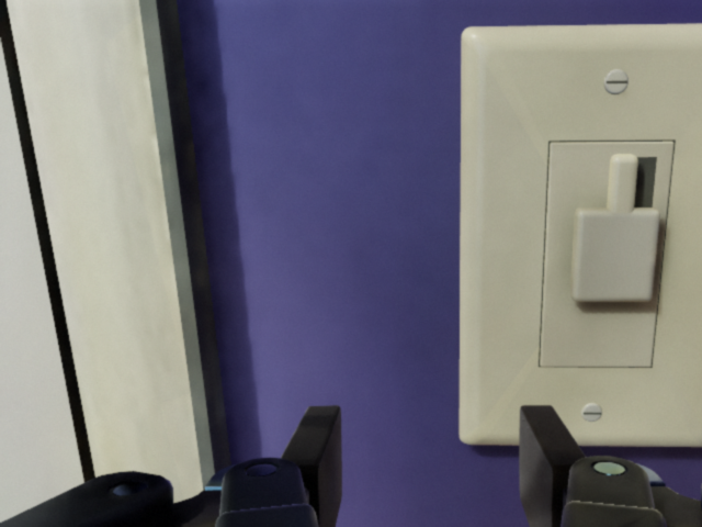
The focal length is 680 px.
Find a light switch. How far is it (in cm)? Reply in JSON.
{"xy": [559, 86], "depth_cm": 17.8}
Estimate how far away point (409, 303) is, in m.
0.21
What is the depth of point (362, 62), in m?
0.18
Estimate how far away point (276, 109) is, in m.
0.19
